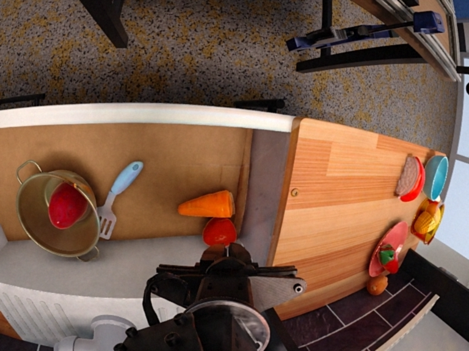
fingertips nearer the blue bowl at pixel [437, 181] or the orange carrot	orange carrot
the spot at pixel [289, 322] alignment move from the gripper axis (centimetres; positive means right and up)	(7.7, -11.9)
the clear amber pot near [422, 226] left-right relation to gripper	right
the spot at pixel [416, 207] horizontal side vs hand	right
